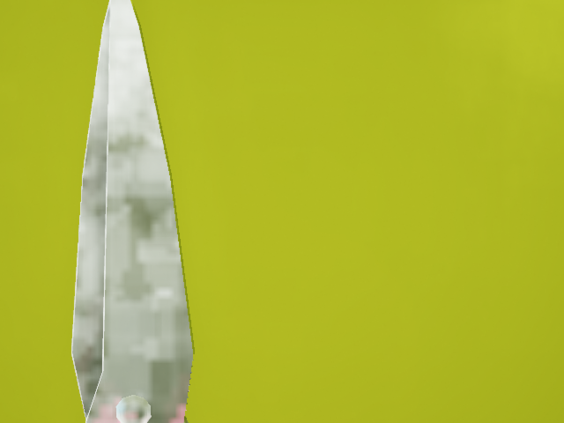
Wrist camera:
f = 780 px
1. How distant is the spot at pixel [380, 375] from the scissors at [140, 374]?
~30 mm
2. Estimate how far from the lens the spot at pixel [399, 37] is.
~92 mm
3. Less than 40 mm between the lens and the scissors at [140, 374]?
no
